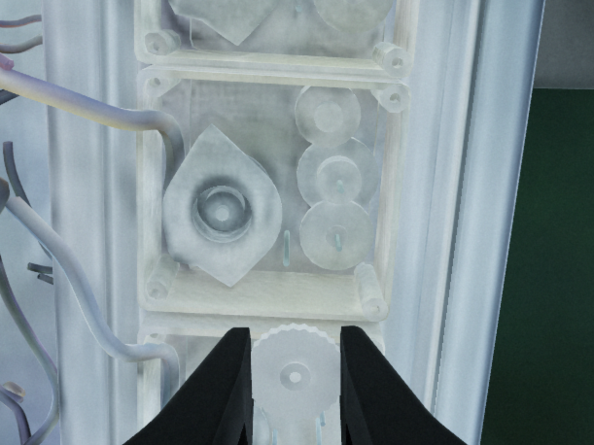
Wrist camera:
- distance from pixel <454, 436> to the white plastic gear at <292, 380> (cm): 4
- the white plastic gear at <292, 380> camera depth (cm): 11
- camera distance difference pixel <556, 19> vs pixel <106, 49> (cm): 70
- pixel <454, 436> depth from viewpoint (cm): 7
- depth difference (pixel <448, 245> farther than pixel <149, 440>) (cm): 11
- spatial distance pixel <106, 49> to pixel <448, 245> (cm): 9
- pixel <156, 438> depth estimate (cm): 7
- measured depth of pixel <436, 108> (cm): 16
